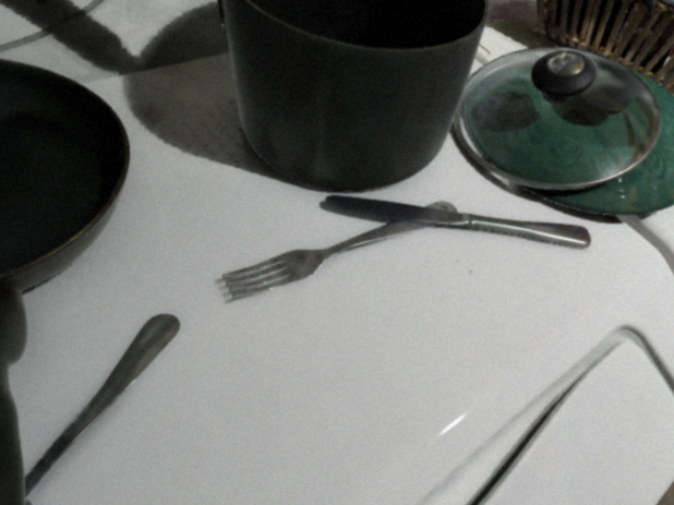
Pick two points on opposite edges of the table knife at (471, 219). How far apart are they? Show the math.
Physical span: about 22.3 cm
Edges: (326, 197), (590, 238)
Apparent span = sqrt((590 - 326)^2 + (238 - 197)^2) = 267 px
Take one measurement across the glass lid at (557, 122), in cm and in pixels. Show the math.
Physical span: about 12.6 cm
Edges: (553, 189), (562, 46)
Apparent span = sqrt((562 - 553)^2 + (189 - 46)^2) = 143 px
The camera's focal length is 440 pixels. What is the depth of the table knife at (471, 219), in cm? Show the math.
Depth = focal length * physical span / apparent span = 440 * 22.3 / 267 = 36.7 cm
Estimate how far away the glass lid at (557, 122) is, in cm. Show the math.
Depth = focal length * physical span / apparent span = 440 * 12.6 / 143 = 38.8 cm
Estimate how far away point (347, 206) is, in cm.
33.8
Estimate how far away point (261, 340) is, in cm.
27.6
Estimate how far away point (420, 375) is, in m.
0.28
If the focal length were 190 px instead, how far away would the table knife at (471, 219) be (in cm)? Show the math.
Depth = focal length * physical span / apparent span = 190 * 22.3 / 267 = 15.9 cm
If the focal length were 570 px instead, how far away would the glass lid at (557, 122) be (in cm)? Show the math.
Depth = focal length * physical span / apparent span = 570 * 12.6 / 143 = 50.2 cm
